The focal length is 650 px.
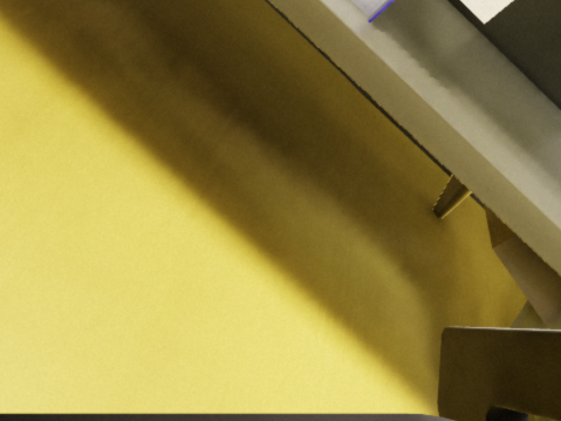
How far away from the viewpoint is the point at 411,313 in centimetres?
48.1

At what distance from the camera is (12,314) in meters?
0.236

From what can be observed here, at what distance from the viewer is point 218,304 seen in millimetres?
331

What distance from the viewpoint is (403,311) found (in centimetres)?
47.4

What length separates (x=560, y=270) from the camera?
32.6cm

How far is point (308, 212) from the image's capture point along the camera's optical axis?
18.09 inches

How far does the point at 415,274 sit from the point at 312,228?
114 mm

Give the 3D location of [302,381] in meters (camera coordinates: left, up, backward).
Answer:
(-0.009, -0.086, -0.346)

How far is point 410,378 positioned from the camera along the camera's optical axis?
1.401 feet

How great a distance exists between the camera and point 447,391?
0.109m

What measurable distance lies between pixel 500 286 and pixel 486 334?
0.573m

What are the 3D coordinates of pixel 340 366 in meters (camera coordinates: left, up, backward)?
(-0.030, -0.084, -0.378)

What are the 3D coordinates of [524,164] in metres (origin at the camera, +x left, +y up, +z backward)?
(-0.116, 0.024, -0.348)

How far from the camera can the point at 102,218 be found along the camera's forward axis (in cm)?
30.3
